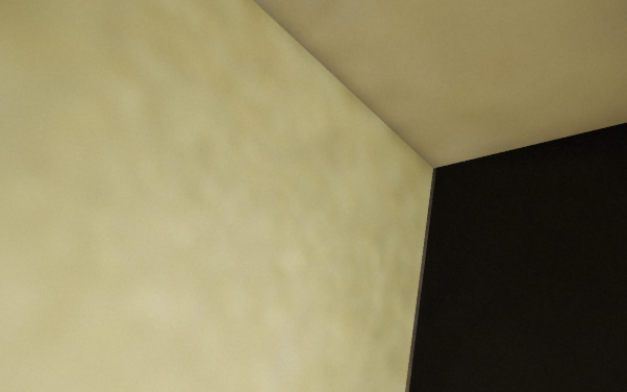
please estimate depth for the spot at pixel (412, 25)
Options: 4.9 ft | 3.3 ft | 2.2 ft | 7.4 ft
7.4 ft
Does the spot at pixel (189, 217) lie farther from the camera than the spot at pixel (329, 371)?
Options: No | Yes
No
What distance separates the spot at pixel (547, 337) from the camera?
Options: 12.4 ft | 7.5 ft | 34.5 ft | 20.7 ft
7.5 ft
